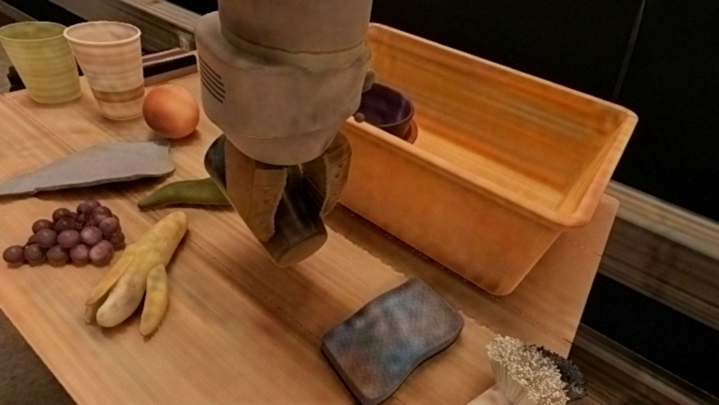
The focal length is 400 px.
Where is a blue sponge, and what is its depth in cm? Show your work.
Position in the image: (380, 337)
Endpoints: (367, 303), (416, 369)
Apparent size = sqrt((416 - 367)**2 + (369 - 303)**2) = 82 px
Real size ~ 6.7 cm
Depth = focal length * real size / apparent size = 400 * 6.7 / 82 = 32.7 cm
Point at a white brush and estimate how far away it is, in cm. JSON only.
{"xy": [511, 369], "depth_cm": 28.1}
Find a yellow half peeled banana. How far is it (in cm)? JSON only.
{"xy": [160, 247], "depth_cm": 36.5}
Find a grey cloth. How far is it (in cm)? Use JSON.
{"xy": [118, 167], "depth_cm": 48.1}
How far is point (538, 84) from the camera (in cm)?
53.0
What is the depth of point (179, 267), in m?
0.384
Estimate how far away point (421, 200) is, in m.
0.388
